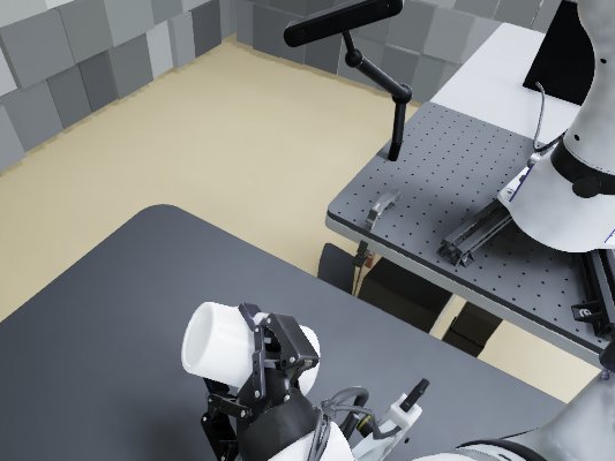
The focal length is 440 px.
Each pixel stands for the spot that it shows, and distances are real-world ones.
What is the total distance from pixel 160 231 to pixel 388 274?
0.638 m

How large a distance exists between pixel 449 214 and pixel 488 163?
0.673 ft

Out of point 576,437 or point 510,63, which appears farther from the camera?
point 510,63

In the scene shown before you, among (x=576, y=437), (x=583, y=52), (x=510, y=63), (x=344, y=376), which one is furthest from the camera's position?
(x=510, y=63)

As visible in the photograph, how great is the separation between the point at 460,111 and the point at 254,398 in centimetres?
92.4

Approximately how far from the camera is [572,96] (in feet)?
3.803

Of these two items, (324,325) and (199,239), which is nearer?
(324,325)

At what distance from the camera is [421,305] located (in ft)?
3.716

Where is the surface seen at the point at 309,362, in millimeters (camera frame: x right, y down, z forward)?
(2, 114, 383)

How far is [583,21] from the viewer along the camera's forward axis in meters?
0.532

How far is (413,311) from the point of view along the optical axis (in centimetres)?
115.6

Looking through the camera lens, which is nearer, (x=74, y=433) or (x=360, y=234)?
(x=74, y=433)

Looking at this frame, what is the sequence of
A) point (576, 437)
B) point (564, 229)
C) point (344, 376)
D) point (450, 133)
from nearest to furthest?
point (576, 437) → point (344, 376) → point (564, 229) → point (450, 133)

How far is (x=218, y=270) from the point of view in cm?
73.8

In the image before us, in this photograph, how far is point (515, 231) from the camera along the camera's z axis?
2.589ft

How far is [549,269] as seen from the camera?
73.4cm

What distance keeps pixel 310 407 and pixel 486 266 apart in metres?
0.456

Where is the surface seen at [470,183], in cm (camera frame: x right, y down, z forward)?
(31.5, -9.0, 87.1)

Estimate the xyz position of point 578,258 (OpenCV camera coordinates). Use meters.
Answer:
(0.446, 0.047, 0.746)

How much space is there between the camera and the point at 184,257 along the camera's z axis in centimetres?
75.0

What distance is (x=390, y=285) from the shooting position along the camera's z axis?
3.830 ft

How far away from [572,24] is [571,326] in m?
0.751

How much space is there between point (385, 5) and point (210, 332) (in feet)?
1.547
